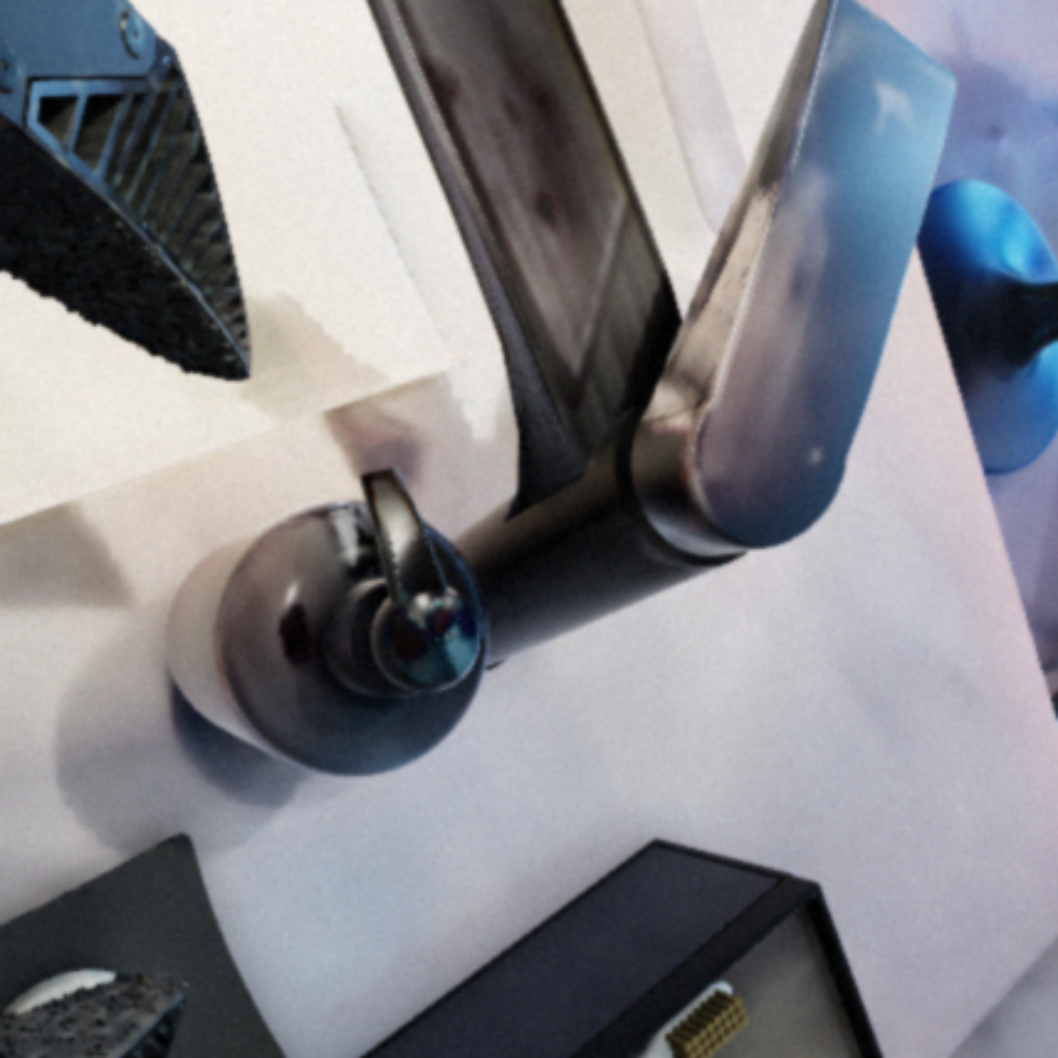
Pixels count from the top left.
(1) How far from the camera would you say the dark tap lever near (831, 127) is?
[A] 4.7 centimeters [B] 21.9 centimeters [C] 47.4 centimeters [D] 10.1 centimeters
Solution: B
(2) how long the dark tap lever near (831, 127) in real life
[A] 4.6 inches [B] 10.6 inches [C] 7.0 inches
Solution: A
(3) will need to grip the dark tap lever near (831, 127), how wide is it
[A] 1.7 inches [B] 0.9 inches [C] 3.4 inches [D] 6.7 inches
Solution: A
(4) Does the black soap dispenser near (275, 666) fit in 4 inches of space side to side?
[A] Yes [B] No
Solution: A
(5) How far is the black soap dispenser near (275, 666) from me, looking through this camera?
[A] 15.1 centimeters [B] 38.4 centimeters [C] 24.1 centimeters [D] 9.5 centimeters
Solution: C
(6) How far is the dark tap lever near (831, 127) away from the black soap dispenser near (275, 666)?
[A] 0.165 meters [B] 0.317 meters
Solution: A
